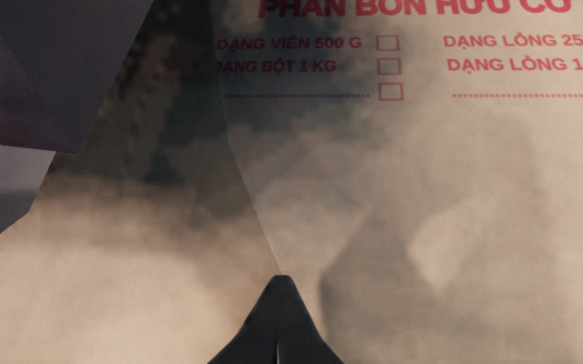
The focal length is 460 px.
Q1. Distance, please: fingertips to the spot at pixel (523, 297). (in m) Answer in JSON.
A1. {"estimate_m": 0.065}

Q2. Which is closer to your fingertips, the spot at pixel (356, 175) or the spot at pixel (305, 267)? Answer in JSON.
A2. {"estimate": "spot at pixel (305, 267)"}

